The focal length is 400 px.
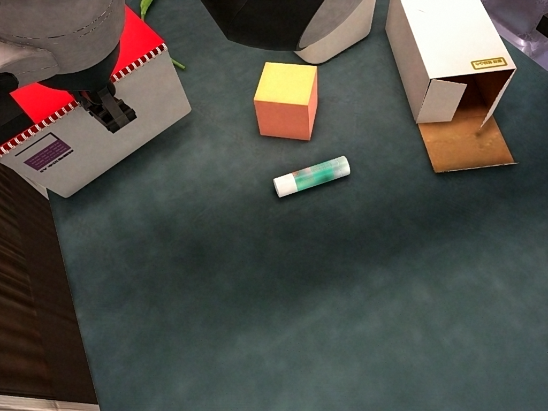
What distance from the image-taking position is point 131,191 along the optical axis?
0.529m

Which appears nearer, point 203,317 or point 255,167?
point 203,317

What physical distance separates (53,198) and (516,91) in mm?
652

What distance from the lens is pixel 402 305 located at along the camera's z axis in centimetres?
42.4

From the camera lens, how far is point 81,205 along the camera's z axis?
20.71 inches

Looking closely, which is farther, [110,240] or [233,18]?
[110,240]

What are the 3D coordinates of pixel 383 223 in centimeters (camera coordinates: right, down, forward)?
(13.1, 2.2, 47.1)

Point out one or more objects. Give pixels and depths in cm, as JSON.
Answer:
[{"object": "white cardboard box", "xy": [446, 97], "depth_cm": 48.6}]

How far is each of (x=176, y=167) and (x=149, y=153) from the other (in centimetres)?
5.0

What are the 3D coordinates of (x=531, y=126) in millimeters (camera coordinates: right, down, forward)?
(337, -104, 518)

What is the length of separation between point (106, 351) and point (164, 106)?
30.3 cm

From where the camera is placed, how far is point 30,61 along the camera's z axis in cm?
21.2

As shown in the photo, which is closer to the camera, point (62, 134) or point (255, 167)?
point (62, 134)

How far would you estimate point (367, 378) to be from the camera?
39.3 cm

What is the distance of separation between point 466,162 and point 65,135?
0.477 m

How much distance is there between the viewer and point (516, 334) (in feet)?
1.310

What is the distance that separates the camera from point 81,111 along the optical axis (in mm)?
426

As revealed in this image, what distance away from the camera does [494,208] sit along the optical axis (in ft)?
1.533
